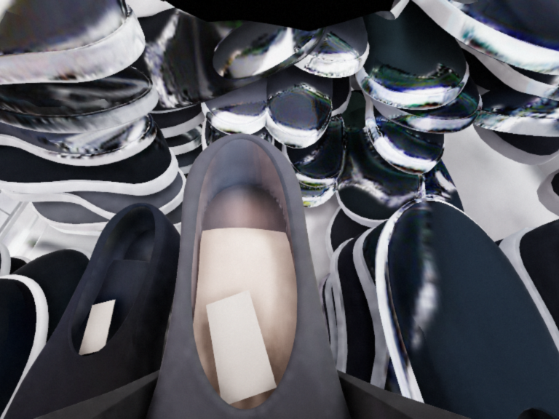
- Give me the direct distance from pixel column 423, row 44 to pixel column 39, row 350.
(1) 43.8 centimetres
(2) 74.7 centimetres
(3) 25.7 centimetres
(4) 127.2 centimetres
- (1)
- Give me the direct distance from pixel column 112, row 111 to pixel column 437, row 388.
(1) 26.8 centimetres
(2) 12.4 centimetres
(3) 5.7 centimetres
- (1)
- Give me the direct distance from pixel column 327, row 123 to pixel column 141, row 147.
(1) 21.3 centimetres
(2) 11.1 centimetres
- (1)
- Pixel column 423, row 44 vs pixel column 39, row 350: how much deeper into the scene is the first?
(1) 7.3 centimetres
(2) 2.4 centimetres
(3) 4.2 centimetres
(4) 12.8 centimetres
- (4)
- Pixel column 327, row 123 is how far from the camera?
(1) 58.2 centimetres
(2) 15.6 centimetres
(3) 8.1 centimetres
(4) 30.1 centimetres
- (4)
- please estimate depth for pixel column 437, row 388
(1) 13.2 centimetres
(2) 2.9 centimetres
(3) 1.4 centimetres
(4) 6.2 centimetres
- (1)
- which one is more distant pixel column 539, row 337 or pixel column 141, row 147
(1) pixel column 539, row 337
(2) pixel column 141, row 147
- (2)
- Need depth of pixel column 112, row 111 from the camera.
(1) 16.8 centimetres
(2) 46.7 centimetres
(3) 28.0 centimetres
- (1)
